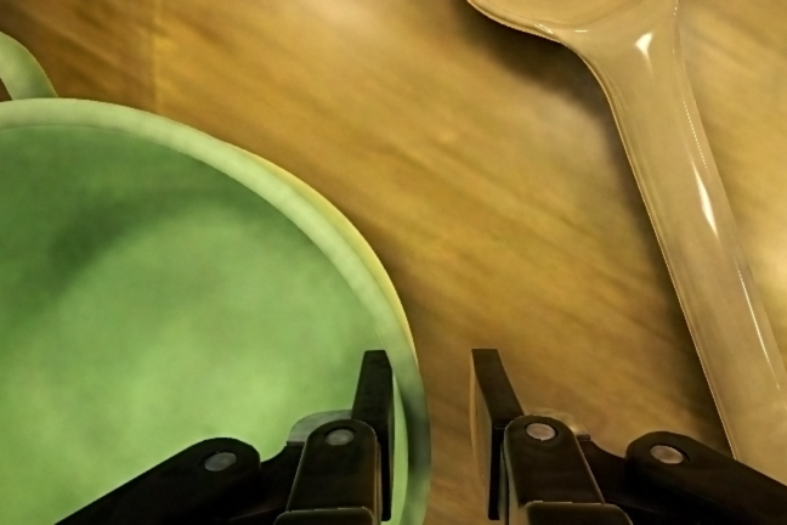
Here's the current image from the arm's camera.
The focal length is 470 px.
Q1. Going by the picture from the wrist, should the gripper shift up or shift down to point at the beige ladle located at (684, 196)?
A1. Go up.

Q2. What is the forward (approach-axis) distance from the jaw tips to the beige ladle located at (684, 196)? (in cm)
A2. 0.6 cm.

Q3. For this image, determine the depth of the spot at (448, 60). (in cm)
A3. About 13.8 cm.

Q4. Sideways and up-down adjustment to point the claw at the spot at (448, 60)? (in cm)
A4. Translate 0.5 cm to the right and 8.5 cm up.

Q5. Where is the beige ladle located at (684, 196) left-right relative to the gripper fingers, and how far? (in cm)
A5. Just about 6.4 cm to the right.

